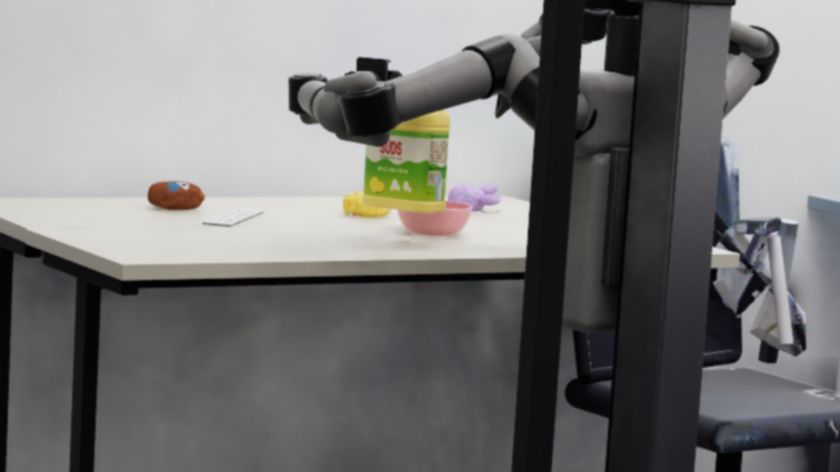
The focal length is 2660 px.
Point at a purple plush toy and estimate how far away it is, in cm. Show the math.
Location: (457, 193)
Opposite edges: (447, 198), (500, 198)
Size in pixels = 500 - 447 = 53 px
True size ≈ 10.1 cm
Depth = focal length · true size / size in pixels = 2660 · 10.1 / 53 = 506.9 cm
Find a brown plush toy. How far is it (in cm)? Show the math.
Location: (190, 196)
Opposite edges: (147, 195), (204, 195)
Size in pixels = 204 - 147 = 57 px
True size ≈ 10.1 cm
Depth = focal length · true size / size in pixels = 2660 · 10.1 / 57 = 471.3 cm
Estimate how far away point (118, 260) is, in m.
4.12
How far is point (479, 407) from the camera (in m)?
5.42
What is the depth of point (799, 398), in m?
5.07
